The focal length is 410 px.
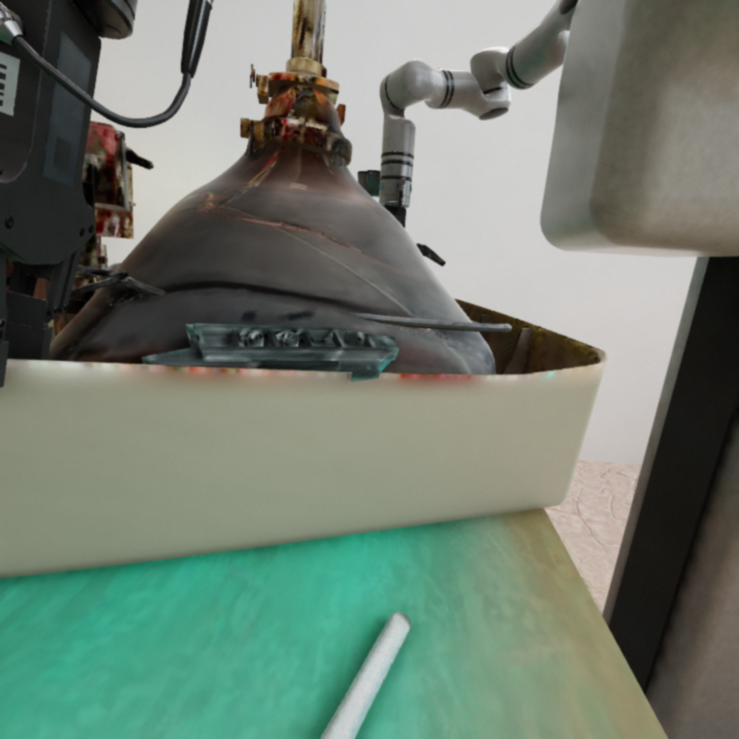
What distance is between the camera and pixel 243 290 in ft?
0.81

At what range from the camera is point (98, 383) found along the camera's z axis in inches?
7.28

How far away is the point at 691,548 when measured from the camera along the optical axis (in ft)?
1.42

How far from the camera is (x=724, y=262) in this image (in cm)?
42.0

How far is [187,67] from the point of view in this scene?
0.537 ft

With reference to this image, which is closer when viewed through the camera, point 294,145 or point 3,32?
point 3,32

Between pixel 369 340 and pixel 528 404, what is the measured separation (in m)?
0.11

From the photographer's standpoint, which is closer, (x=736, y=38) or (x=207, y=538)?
(x=207, y=538)

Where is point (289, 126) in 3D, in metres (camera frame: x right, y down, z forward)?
(-0.069, -0.208, 0.347)

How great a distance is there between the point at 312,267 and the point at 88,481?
172 mm

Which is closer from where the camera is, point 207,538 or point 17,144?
point 17,144

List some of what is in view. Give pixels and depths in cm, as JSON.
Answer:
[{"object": "cream television casing", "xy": [503, 385], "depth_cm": 24.7}, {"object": "white wrench", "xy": [346, 710], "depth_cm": 14.6}, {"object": "dark bracket", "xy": [300, 349], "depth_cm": 21.5}]

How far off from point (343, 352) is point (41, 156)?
0.15 metres

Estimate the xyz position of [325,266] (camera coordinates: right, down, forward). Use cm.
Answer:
(-3.0, -7.0, 27.3)

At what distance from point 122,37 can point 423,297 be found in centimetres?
21.2

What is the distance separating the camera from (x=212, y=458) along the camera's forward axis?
20.9 cm

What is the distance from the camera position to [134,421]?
0.19 meters

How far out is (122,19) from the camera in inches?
6.06
